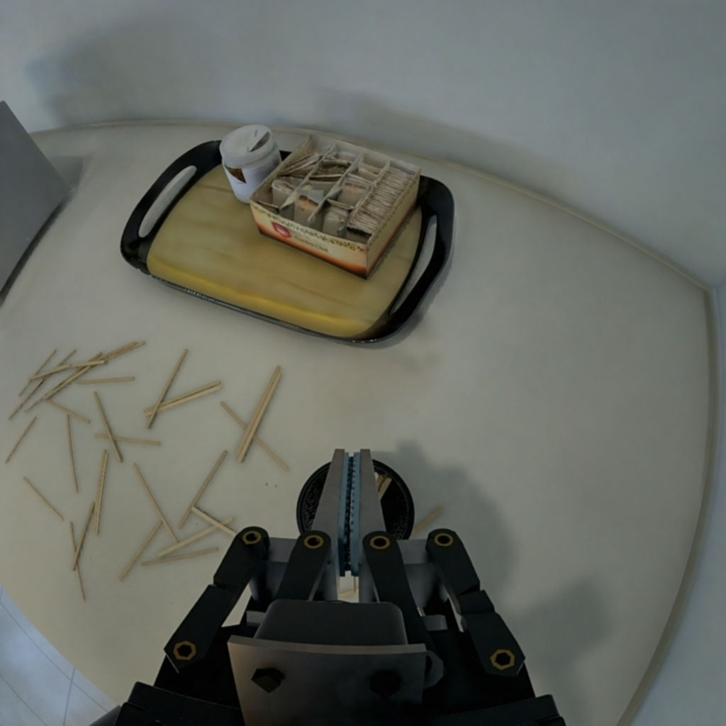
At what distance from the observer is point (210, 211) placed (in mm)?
478

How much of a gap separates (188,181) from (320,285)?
0.32 metres

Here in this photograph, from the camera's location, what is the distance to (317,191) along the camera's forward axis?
15.52 inches

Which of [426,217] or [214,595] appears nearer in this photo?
[214,595]

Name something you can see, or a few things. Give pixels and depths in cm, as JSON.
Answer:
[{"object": "cardboard tea box", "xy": [362, 263], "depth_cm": 39.8}, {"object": "tray", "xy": [189, 260], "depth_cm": 44.9}]

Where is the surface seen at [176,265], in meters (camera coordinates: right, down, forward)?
(-0.261, -0.136, 0.448)

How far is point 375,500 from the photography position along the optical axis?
0.432ft

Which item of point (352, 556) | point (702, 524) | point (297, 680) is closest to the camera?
point (297, 680)

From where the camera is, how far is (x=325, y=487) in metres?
0.14

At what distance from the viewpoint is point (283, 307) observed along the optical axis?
42.1cm

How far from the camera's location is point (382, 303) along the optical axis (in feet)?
1.38

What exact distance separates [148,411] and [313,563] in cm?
37.7

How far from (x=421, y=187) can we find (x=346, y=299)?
203 millimetres

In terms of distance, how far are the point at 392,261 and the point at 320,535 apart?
384 mm

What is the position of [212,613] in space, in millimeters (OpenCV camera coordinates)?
(-39, 65, 73)

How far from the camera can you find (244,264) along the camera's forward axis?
1.456ft

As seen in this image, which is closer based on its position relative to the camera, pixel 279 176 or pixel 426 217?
pixel 279 176

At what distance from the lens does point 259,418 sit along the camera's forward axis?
1.237ft
